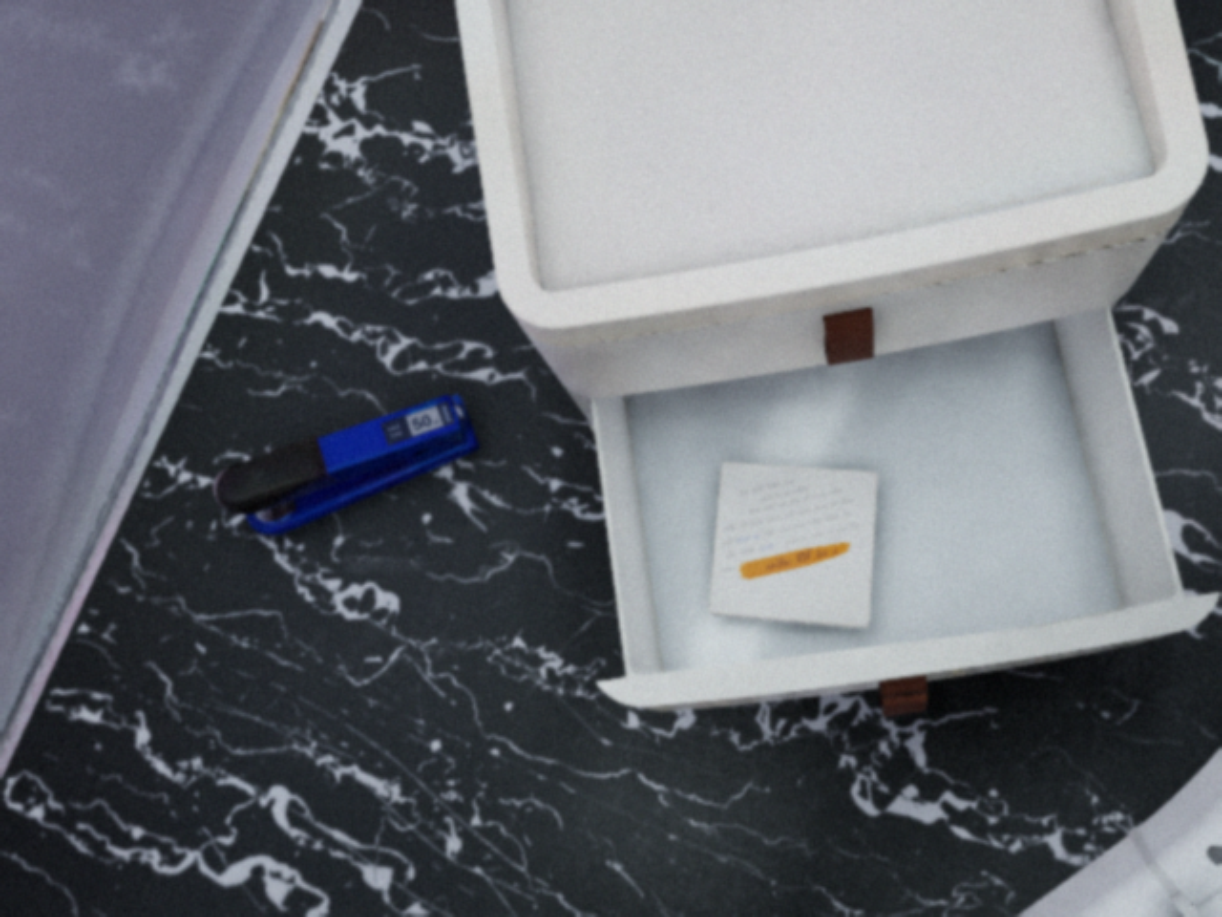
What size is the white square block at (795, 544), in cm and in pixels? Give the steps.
Actual span ≈ 7.9 cm
Edges: (714, 537), (874, 551)
Apparent span = √((874 − 714)² + (551 − 537)²) = 161 px
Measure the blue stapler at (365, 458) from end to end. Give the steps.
Actual span ≈ 14.9 cm
Edges: (230, 509), (469, 420)
Apparent span = √((469 − 230)² + (509 − 420)²) = 255 px
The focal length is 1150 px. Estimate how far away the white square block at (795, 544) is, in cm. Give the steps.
Depth = focal length × actual span / apparent span = 1150 × 7.9 / 161 = 56.4 cm
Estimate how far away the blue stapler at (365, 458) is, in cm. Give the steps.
Depth = focal length × actual span / apparent span = 1150 × 14.9 / 255 = 67.2 cm
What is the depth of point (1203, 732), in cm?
61.0
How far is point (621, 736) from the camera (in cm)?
66.1
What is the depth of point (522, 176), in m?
0.476
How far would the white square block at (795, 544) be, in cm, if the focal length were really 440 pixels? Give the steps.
Depth = focal length × actual span / apparent span = 440 × 7.9 / 161 = 21.6 cm
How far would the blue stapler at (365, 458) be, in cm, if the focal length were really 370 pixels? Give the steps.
Depth = focal length × actual span / apparent span = 370 × 14.9 / 255 = 21.6 cm
